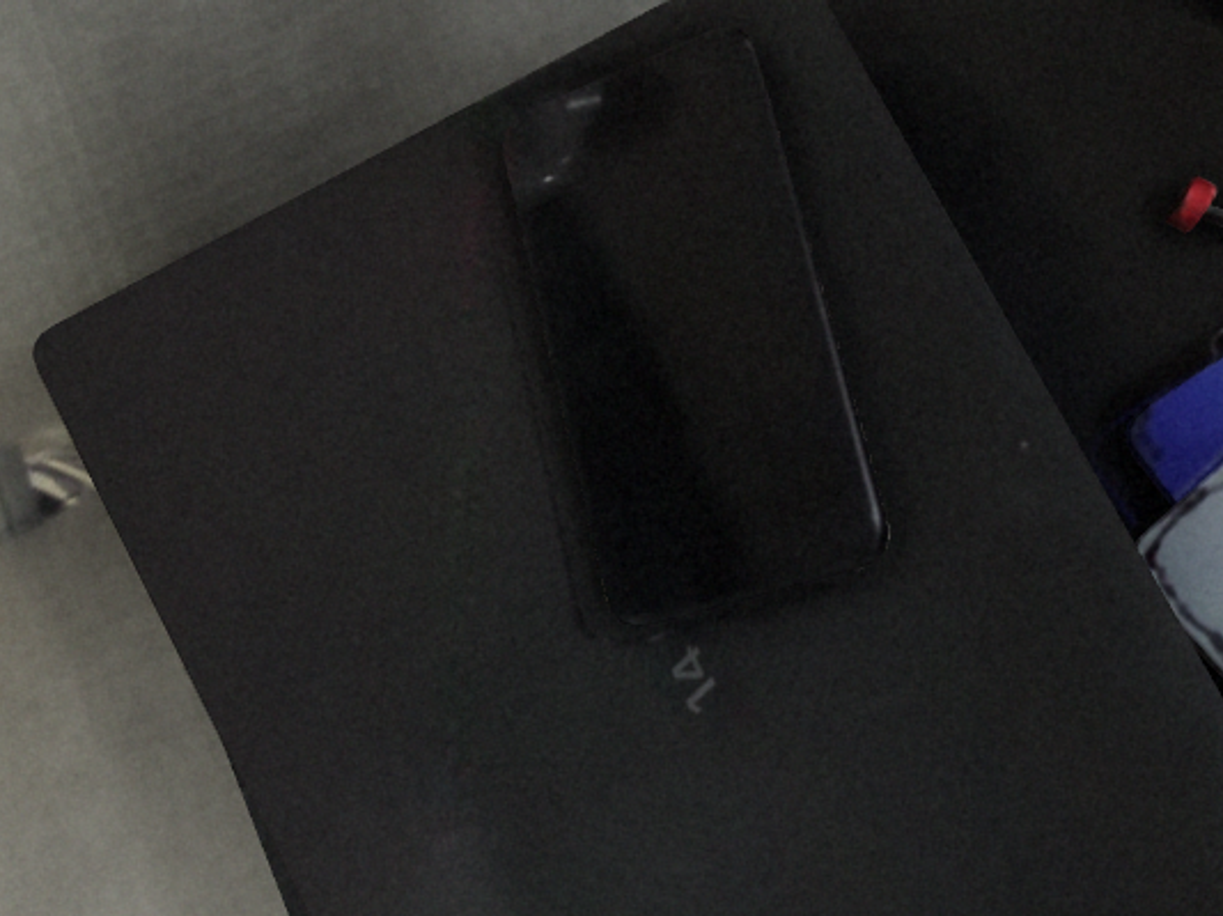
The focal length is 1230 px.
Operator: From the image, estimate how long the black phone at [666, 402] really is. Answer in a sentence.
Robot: The object referred to as the black phone at [666, 402] is roughly 5.9 inches long.
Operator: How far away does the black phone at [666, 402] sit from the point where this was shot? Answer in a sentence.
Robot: The estimated depth of the black phone at [666, 402] from the camera is 12.9 inches.
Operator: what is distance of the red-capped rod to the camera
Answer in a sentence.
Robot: The distance between the lens and the red-capped rod is 14.3 inches.
